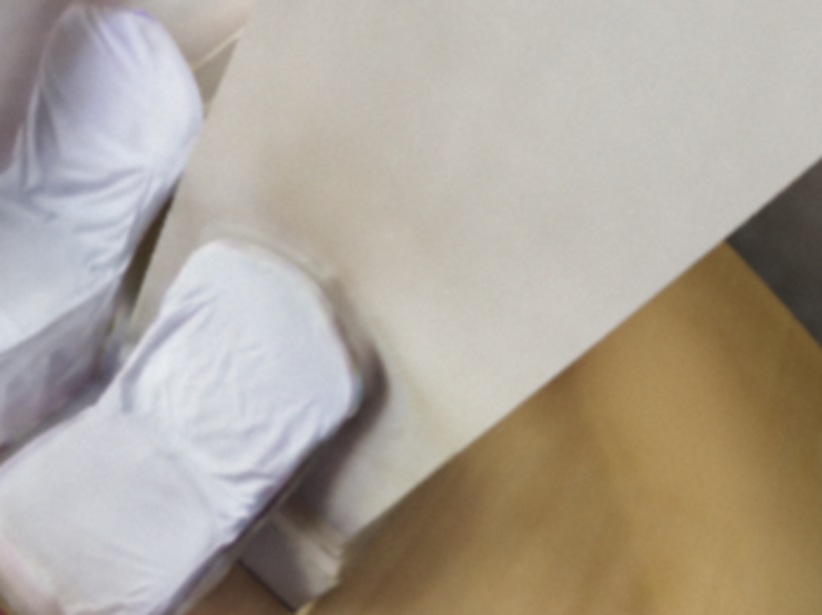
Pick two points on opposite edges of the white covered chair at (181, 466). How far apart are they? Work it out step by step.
Actual size ≈ 42.6 cm
Edge pixels: (102, 394), (255, 534)
Size in the image = sqrt((255 - 102)^2 + (534 - 394)^2) = 207 px
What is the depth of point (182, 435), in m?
1.478
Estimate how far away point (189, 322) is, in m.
1.340
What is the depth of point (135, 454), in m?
1.463
